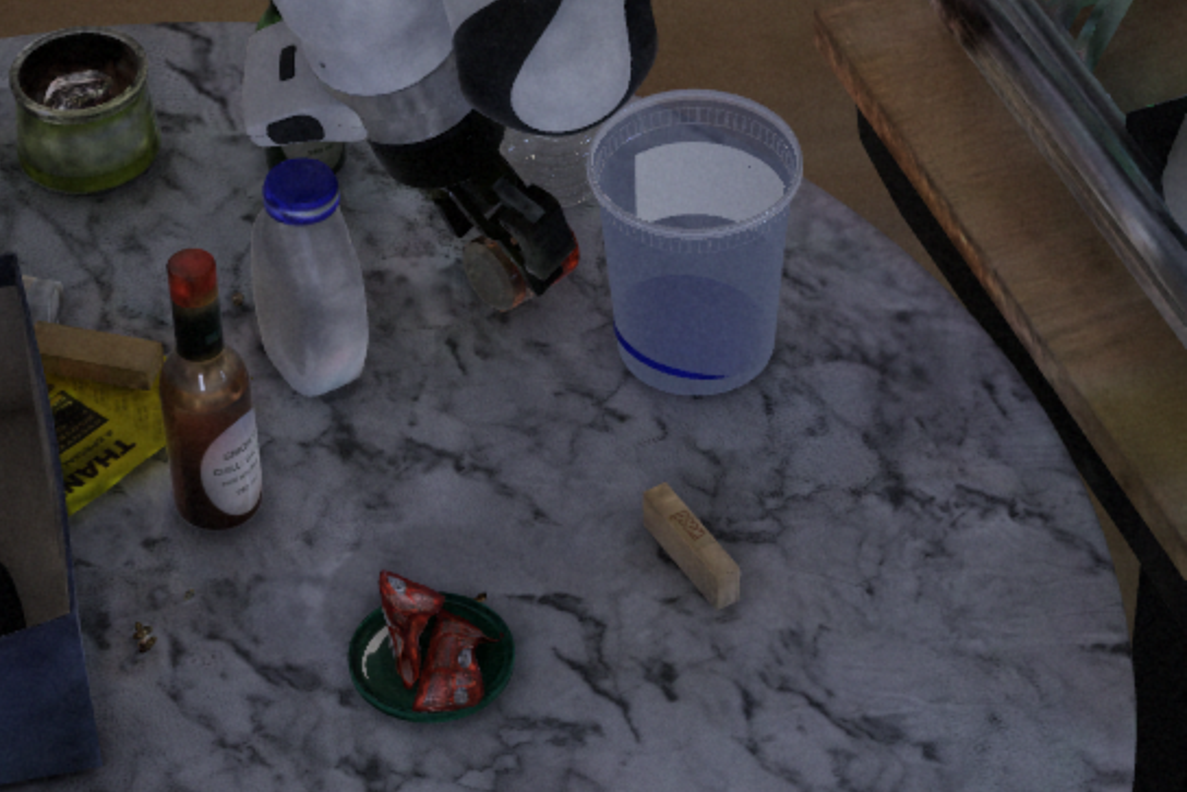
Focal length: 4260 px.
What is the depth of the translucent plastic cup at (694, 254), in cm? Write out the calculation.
True size ≈ 16.7 cm
Edges: (694, 89), (694, 394)
Size in pixels = 394 − 89 = 305 px
Depth = focal length × true size / size in pixels = 4260 × 16.7 / 305 = 233.3 cm
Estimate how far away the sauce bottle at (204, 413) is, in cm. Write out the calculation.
True size ≈ 4.8 cm
Edges: (161, 418), (252, 408)
Size in pixels = √((252 − 161)² + (418 − 408)²) = 92 px
Depth = focal length × true size / size in pixels = 4260 × 4.8 / 92 = 222.3 cm
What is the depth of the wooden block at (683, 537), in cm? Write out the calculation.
True size ≈ 7.9 cm
Edges: (644, 491), (737, 600)
Size in pixels = √((737 − 644)² + (600 − 491)²) = 143 px
Depth = focal length × true size / size in pixels = 4260 × 7.9 / 143 = 235.3 cm
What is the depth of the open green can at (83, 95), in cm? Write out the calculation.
True size ≈ 10.1 cm
Edges: (75, 26), (95, 194)
Size in pixels = √((95 − 75)² + (194 − 26)²) = 169 px
Depth = focal length × true size / size in pixels = 4260 × 10.1 / 169 = 254.6 cm
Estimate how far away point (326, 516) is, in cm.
230.1
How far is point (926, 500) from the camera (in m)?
2.293
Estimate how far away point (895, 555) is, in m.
2.265
